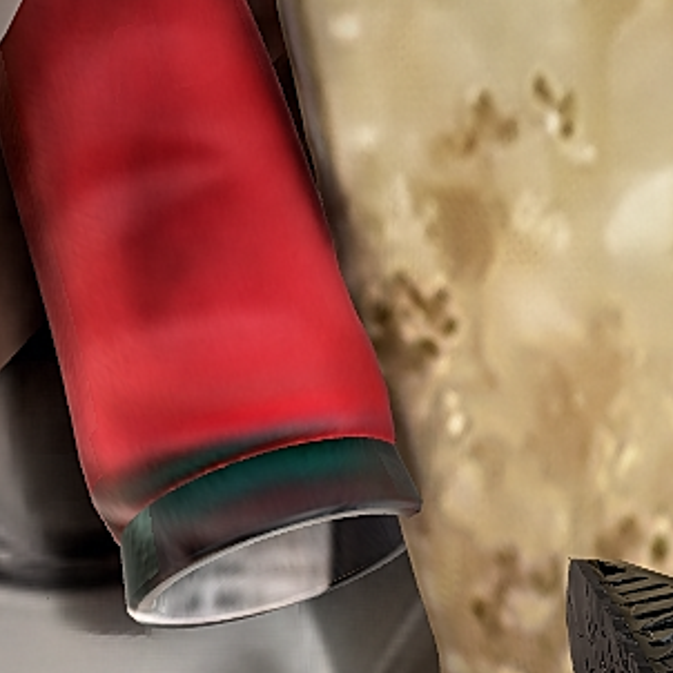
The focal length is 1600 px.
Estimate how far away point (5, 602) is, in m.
0.235
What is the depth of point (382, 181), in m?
0.238
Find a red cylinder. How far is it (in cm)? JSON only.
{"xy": [154, 159], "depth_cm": 23.0}
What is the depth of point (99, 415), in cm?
22.1
